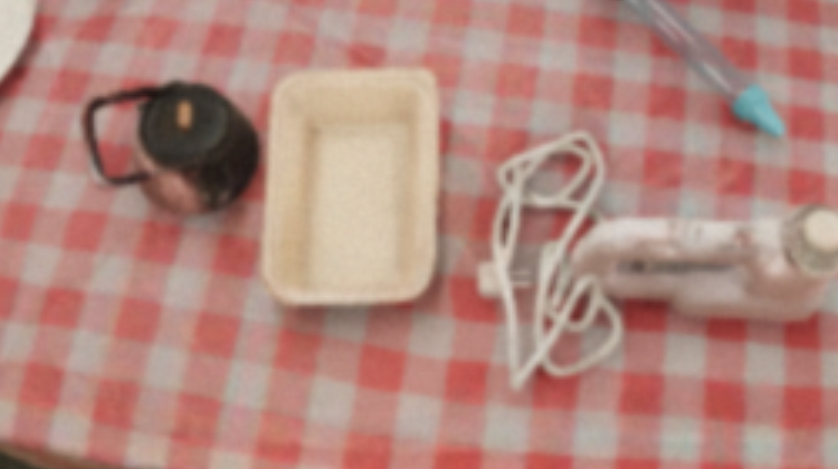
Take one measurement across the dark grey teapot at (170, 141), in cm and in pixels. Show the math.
Actual size: about 9.9 cm
Edges: (170, 81), (170, 214)
Size in the image = 214 - 81 = 133 px
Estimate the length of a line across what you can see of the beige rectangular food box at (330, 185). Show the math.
Actual size: about 12.5 cm
Edges: (264, 185), (438, 185)
Size in the image = 438 - 264 = 174 px
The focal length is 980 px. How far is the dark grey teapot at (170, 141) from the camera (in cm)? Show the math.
Distance from the camera = focal length * actual size / size in the image = 980 * 9.9 / 133 = 72.9 cm
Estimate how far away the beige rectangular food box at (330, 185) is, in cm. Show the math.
Distance from the camera = focal length * actual size / size in the image = 980 * 12.5 / 174 = 70.4 cm
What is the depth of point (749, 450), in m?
0.682
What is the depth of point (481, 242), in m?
0.732
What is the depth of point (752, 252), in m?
0.649
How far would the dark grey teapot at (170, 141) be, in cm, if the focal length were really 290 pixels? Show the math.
Distance from the camera = focal length * actual size / size in the image = 290 * 9.9 / 133 = 21.6 cm
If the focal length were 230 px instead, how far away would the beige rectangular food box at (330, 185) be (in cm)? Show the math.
Distance from the camera = focal length * actual size / size in the image = 230 * 12.5 / 174 = 16.5 cm
